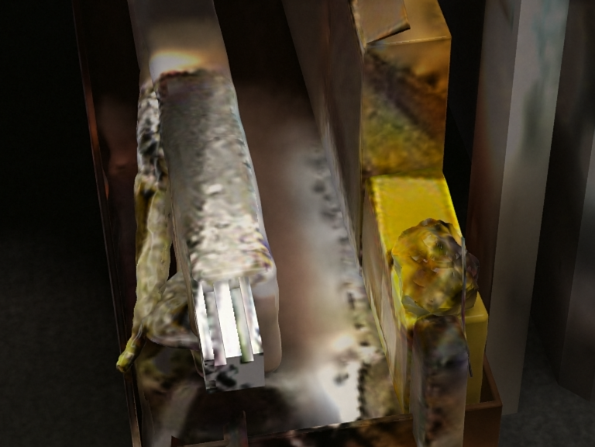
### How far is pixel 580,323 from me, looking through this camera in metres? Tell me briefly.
The range from the camera to pixel 580,323 is 1.33 meters.

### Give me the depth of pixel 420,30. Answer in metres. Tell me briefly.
Along the camera's viewing axis, pixel 420,30 is 1.06 meters out.

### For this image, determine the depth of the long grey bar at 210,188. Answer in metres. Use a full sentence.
The distance from the camera to the long grey bar at 210,188 comes out to 1.11 meters.

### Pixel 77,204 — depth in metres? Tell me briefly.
Pixel 77,204 appears at a camera distance of 1.55 meters.

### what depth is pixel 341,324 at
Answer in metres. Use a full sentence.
Seen from the camera, pixel 341,324 lies at a depth of 1.16 meters.

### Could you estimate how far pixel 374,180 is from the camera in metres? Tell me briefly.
The depth of pixel 374,180 is 1.12 meters.

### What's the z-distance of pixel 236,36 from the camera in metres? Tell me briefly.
Pixel 236,36 has a depth from the camera of 1.39 meters.

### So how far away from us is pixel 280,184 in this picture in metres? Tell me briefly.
The z-distance from the camera to pixel 280,184 is 1.26 meters.

